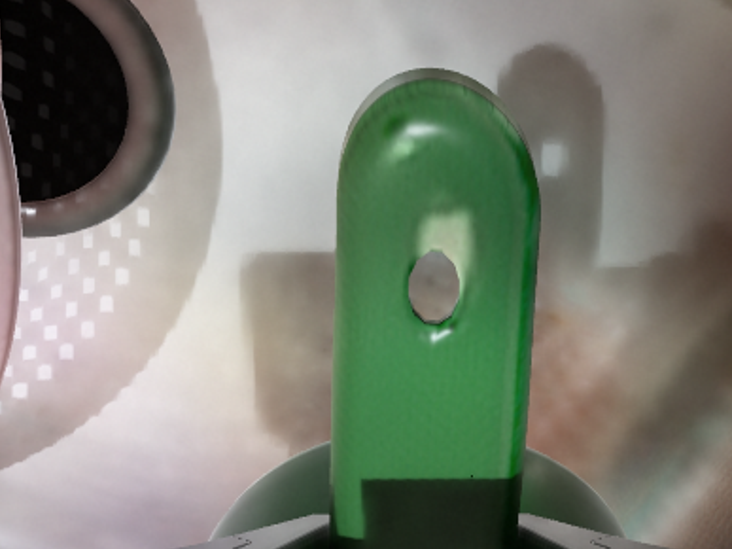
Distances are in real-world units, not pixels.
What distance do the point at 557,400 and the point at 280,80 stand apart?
0.451 ft

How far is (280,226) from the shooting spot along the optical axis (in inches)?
13.74

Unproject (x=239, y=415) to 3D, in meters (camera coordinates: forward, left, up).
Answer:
(0.387, 0.041, -0.045)

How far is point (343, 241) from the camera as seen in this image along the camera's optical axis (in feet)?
0.53

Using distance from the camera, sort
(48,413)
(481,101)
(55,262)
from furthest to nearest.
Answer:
(48,413)
(55,262)
(481,101)

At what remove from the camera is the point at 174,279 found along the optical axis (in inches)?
14.20

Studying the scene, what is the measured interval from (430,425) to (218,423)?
22.8 cm

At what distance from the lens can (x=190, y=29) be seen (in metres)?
0.31

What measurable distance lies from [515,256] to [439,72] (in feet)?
0.09

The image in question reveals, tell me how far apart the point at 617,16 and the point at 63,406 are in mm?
212

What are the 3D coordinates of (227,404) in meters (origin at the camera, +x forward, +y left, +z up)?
(0.385, 0.044, -0.041)

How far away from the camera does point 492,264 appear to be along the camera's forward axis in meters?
0.16

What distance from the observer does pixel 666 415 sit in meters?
0.38

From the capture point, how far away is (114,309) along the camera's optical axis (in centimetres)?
36.7

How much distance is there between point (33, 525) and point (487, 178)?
30.5cm

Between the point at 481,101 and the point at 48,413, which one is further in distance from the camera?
the point at 48,413

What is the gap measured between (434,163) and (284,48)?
0.17m

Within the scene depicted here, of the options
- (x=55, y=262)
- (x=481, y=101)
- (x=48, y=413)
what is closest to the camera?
(x=481, y=101)

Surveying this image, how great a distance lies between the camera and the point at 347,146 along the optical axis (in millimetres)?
157

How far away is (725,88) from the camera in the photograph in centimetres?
31.6

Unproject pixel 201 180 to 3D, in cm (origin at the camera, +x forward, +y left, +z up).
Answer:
(34.1, 4.7, 2.7)

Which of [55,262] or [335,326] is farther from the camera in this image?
[55,262]
